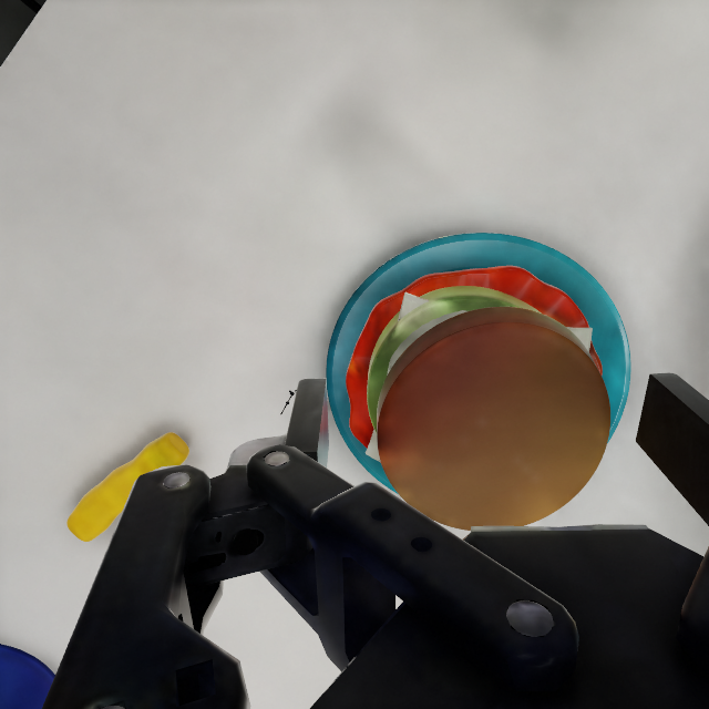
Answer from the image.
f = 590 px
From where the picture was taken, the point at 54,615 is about 9.5 in away.
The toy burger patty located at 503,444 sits 6.7 in from the camera.
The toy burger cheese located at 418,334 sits 6.7 in from the camera.
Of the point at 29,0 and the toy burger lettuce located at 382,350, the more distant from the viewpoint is the point at 29,0.
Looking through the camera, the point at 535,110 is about 7.3 in away.
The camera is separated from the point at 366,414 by 7.6 in.
